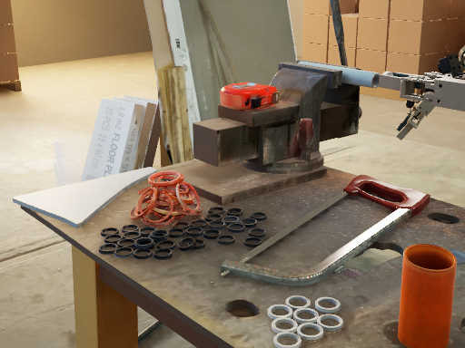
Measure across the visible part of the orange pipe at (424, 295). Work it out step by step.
Physical size ≈ 4.8 cm
Opposite edges: (400, 294), (452, 298)
Apparent size = √((452 − 400)² + (298 − 294)²) = 52 px
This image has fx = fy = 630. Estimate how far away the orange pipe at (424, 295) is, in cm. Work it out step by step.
Distance = focal length × physical size ÷ apparent size = 630 × 4.8 ÷ 52 = 58.2 cm
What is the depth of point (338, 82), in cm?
109.3
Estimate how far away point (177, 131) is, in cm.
238.1
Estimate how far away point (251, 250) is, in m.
0.808
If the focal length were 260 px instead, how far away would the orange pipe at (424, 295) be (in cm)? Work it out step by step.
Distance = focal length × physical size ÷ apparent size = 260 × 4.8 ÷ 52 = 24.0 cm
